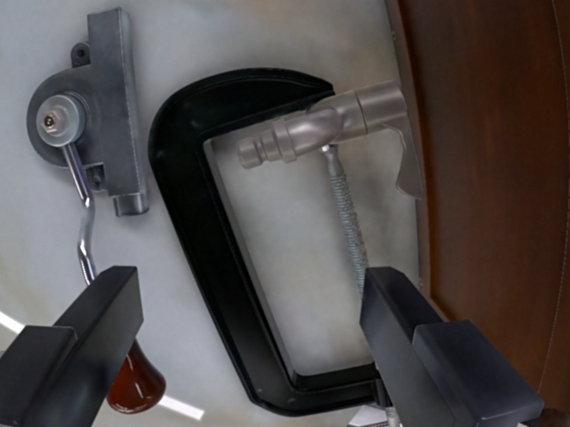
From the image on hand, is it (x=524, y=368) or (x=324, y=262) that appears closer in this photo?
(x=524, y=368)

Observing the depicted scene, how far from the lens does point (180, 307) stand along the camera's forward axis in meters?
0.308

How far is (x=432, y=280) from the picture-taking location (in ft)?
0.931

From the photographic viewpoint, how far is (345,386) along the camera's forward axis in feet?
0.995

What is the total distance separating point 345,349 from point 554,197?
23.8cm

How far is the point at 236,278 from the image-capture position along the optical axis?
29.0 cm

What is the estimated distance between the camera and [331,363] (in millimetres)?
330

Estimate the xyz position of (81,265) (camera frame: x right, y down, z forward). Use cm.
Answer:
(-13.2, 3.3, 22.9)

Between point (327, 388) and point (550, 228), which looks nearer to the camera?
point (550, 228)

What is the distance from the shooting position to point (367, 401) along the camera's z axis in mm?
312

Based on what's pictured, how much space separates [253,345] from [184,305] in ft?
0.215

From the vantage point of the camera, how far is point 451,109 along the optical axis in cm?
20.9

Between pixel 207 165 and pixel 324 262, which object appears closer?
pixel 207 165

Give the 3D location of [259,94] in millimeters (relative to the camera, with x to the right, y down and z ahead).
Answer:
(-16, -78, 249)

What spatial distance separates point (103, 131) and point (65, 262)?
125 mm

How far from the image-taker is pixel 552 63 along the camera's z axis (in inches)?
4.53

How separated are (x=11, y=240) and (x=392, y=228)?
1.070 feet

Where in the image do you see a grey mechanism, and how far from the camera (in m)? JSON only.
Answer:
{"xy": [92, 107], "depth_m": 0.243}
